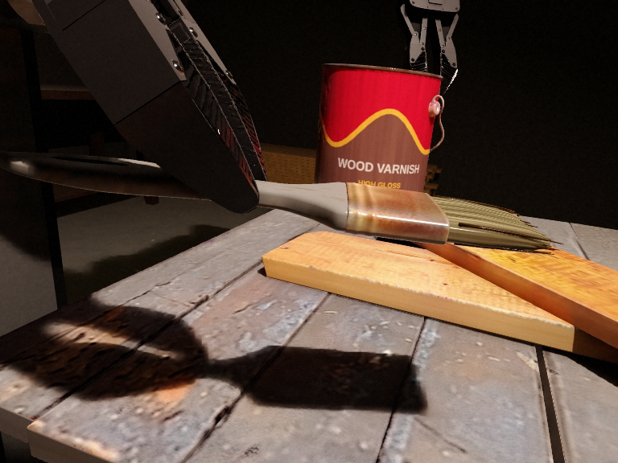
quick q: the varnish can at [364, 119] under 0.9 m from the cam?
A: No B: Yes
B
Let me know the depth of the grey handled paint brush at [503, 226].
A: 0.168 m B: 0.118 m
A
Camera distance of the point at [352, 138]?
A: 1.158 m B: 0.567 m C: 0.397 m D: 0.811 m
B
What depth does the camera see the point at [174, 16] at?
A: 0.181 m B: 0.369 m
A
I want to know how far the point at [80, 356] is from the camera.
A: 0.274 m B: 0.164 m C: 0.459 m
A
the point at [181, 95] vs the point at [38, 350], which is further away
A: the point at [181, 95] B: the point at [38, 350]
B
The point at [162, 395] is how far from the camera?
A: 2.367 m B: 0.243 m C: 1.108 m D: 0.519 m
B
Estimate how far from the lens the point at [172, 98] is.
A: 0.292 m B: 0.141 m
B
